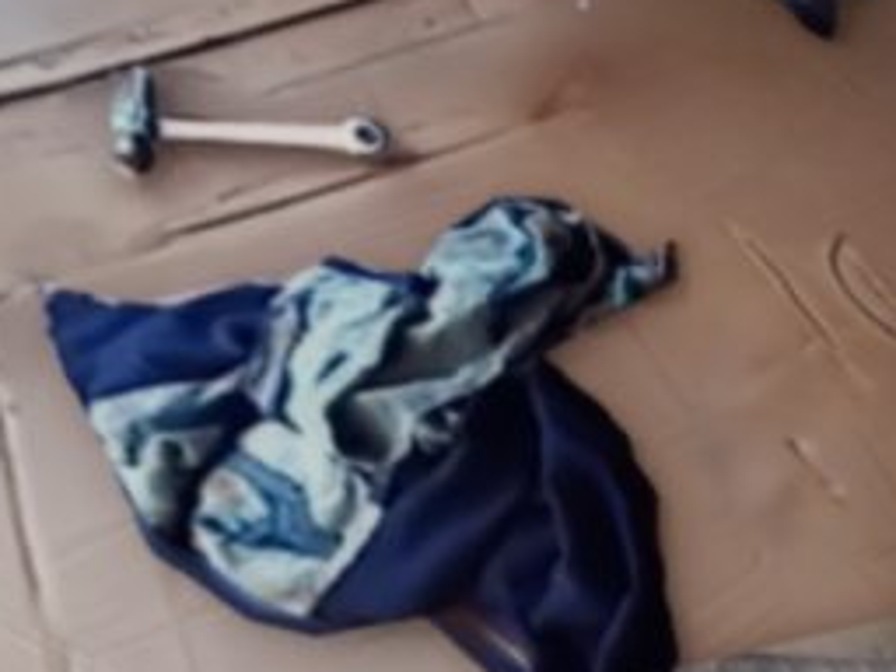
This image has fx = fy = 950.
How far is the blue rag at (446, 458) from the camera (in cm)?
51.9
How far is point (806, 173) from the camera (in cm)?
72.3
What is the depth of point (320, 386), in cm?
51.4
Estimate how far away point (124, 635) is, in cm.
49.5
